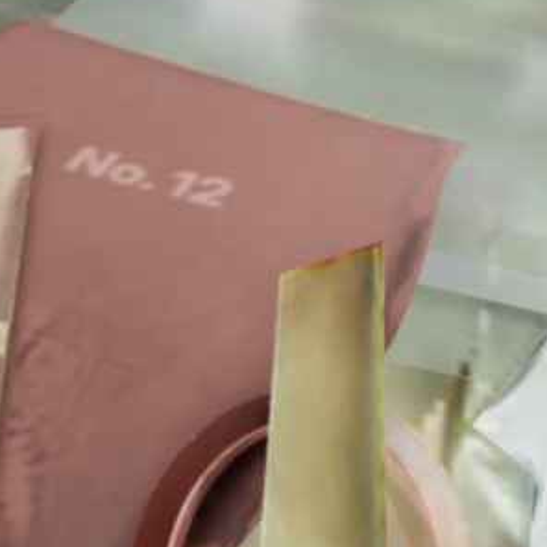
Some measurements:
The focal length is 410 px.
distance from camera to the point at x=84, y=422 (centimetres): 18.2
the point at x=165, y=135–the point at x=84, y=422 distance (centimetres): 16.6
camera range to the point at x=248, y=89 (centimetres): 29.2
the point at x=292, y=457 distance from viewpoint (centimetres): 9.5
farther target (the point at x=30, y=132, the point at x=335, y=538): point at x=30, y=132
the point at x=93, y=405 depth (centimetres): 18.5
the point at x=165, y=135 distance from viewpoint (centimetres): 26.9
